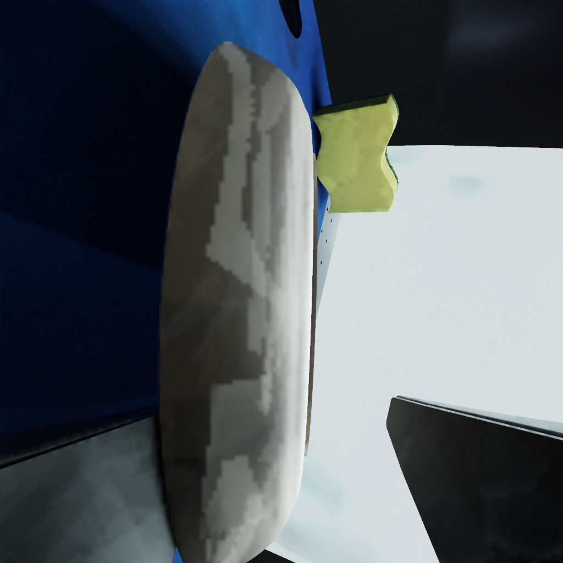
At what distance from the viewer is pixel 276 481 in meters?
0.068

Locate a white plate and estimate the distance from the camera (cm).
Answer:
[238,357], 5.6 cm

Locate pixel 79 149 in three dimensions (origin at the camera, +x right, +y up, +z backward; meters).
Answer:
(-0.064, 0.042, -0.097)

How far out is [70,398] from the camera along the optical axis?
108 mm

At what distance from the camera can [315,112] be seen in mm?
280

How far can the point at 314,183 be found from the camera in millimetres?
96

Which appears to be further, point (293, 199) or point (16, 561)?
point (293, 199)

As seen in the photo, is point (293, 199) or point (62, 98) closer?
point (293, 199)

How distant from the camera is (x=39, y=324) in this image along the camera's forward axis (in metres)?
0.095

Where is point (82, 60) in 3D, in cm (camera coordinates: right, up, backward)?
(-6.1, 6.8, -9.4)

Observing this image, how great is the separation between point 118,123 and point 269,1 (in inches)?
5.64

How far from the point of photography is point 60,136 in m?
0.092

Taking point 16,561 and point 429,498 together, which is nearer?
point 16,561

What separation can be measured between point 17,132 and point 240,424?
95 millimetres

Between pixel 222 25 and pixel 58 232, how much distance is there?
0.128 m

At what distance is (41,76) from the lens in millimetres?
85

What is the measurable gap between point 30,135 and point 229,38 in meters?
0.117

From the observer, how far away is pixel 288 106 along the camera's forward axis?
3.07 inches
